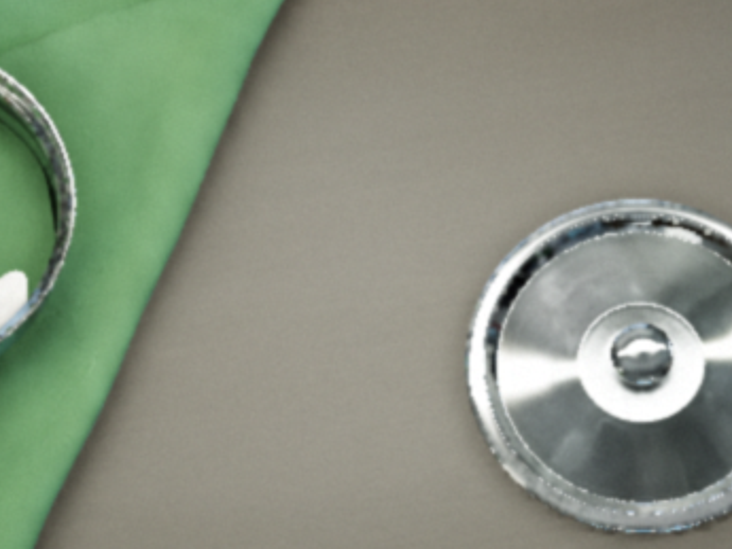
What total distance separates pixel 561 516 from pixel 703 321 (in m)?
0.07

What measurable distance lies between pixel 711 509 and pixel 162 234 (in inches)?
6.82

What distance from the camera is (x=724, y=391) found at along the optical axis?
3.900ft

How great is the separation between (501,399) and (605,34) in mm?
116

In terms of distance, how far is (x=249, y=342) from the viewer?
1.20 metres

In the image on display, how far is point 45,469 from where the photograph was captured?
1.17m

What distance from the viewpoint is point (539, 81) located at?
1224 millimetres

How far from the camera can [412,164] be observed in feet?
3.99

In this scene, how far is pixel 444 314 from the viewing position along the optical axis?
47.26 inches

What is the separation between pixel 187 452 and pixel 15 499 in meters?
0.05

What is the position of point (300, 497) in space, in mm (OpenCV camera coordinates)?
(-18, 62, 1183)

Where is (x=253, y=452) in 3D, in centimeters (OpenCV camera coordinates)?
(-3.2, 5.0, 118.7)

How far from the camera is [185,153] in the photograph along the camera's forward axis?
1.21 meters

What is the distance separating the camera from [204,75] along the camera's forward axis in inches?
47.68
